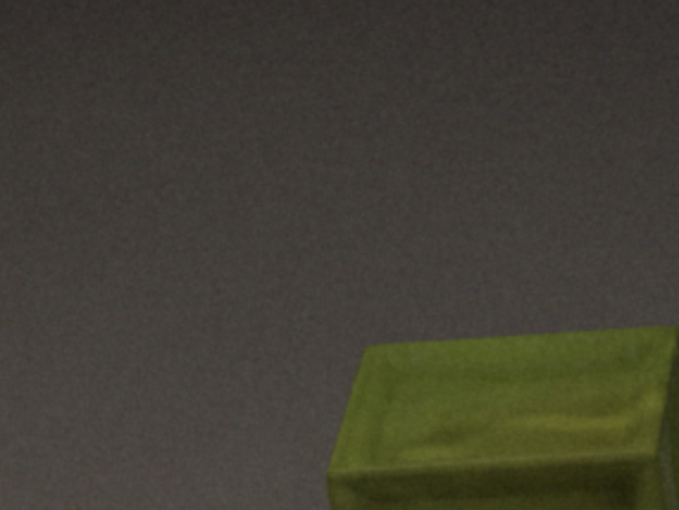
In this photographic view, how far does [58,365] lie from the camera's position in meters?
1.133

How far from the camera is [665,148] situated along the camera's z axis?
47.45 inches

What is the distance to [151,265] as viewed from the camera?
117.9 centimetres

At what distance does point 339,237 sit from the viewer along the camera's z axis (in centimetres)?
118.1

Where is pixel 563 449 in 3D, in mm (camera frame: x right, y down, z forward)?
(36, 31, 931)

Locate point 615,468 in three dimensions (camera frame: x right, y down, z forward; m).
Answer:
(0.044, 0.034, 0.921)

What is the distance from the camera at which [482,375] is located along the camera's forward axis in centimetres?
96.8

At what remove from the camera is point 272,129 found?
124.7cm

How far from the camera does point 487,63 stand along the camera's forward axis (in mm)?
1271

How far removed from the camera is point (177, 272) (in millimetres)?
1173

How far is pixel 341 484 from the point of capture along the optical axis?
928mm
